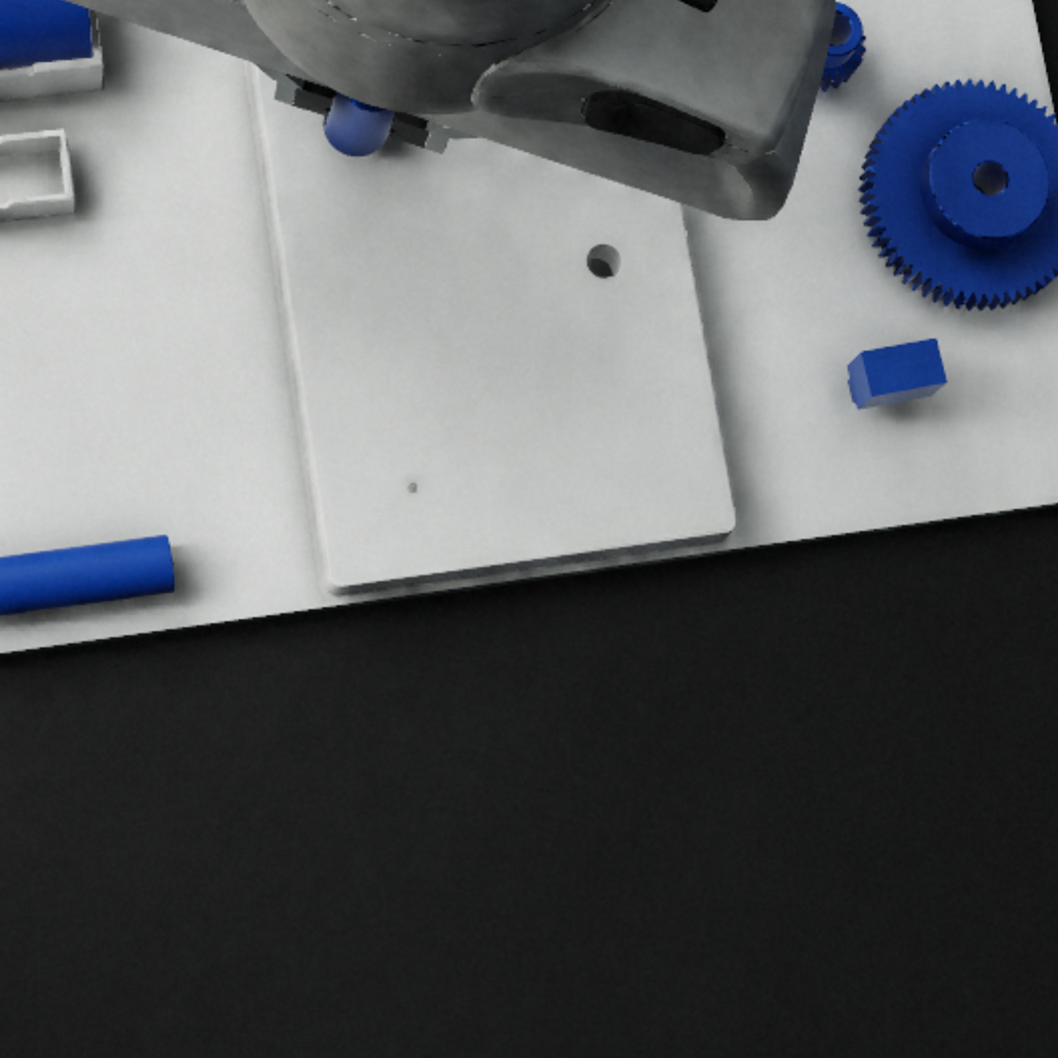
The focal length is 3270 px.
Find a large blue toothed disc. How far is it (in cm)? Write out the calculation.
Pixel: (998, 155)
Edges: (893, 114), (1055, 276)
Apparent size = sqrt((1055 - 893)**2 + (276 - 114)**2) = 229 px
Physical size ~ 6.2 cm
Depth = focal length * physical size / apparent size = 3270 * 6.2 / 229 = 88.5 cm
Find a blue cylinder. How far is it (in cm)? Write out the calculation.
Pixel: (97, 580)
Edges: (80, 545), (89, 605)
Apparent size = sqrt((89 - 80)**2 + (605 - 545)**2) = 61 px
Physical size ~ 1.5 cm
Depth = focal length * physical size / apparent size = 3270 * 1.5 / 61 = 80.4 cm
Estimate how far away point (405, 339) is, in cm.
83.5
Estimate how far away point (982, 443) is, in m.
0.875
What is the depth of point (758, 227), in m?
0.877
